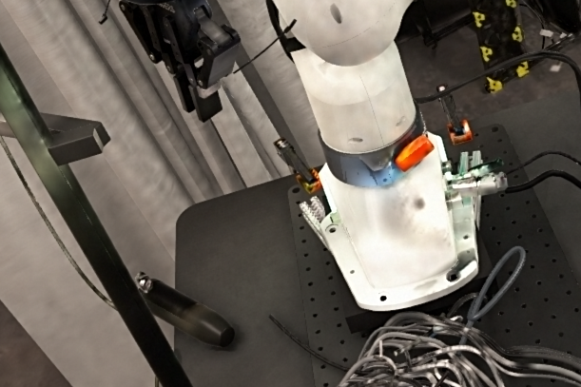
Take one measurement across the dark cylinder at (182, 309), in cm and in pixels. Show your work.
Actual span ≈ 3.9 cm
Endpoints: (174, 326), (190, 297)
Span in the image = √((190 - 174)² + (326 - 297)²) = 33 px
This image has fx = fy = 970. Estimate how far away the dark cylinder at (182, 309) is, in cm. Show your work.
Distance = focal length · actual span / span in the image = 970 · 3.9 / 33 = 114.6 cm
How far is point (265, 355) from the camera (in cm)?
112.4
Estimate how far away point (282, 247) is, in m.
1.260
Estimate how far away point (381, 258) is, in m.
1.043
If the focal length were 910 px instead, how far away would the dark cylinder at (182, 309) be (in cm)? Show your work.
Distance = focal length · actual span / span in the image = 910 · 3.9 / 33 = 107.5 cm
